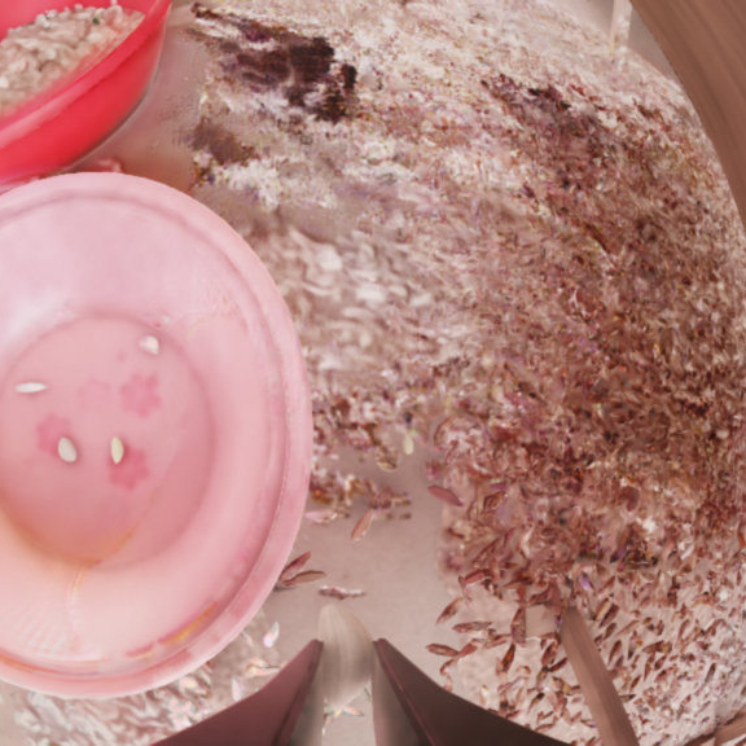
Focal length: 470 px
I need to move sideways to line up with the pink plastic basin seen at [165, 591], and the move is 13.0 centimeters to the left.
